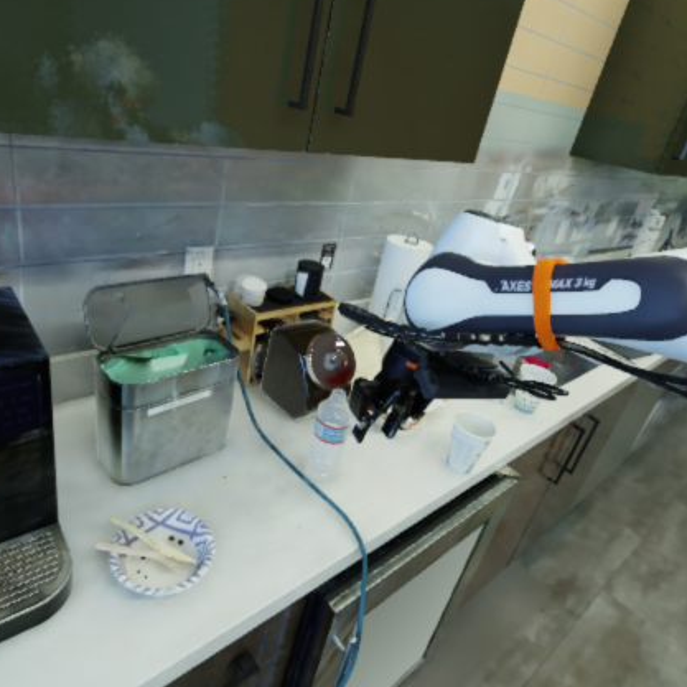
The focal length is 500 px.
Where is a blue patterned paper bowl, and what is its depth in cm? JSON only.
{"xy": [182, 526], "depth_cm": 80.7}
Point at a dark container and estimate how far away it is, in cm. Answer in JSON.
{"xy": [289, 355], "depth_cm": 109.5}
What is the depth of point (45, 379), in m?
0.635
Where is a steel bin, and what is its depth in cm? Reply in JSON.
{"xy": [145, 341], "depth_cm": 90.8}
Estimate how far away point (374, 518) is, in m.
0.915
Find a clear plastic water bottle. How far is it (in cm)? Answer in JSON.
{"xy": [327, 430], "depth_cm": 91.6}
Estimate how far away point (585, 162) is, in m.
2.143
